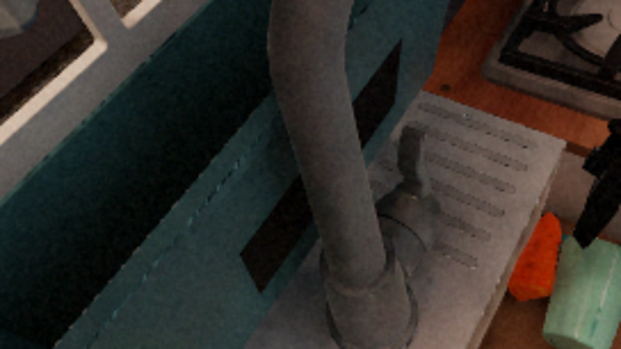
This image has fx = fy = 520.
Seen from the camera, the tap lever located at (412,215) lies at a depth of 25cm.
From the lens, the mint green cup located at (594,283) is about 32cm away.
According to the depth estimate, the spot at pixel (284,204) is 20cm from the camera.
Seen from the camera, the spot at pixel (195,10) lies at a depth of 18cm.
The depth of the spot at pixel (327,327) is 29cm.
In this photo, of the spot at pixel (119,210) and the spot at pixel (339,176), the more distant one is the spot at pixel (119,210).
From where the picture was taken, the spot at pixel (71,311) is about 19cm away.
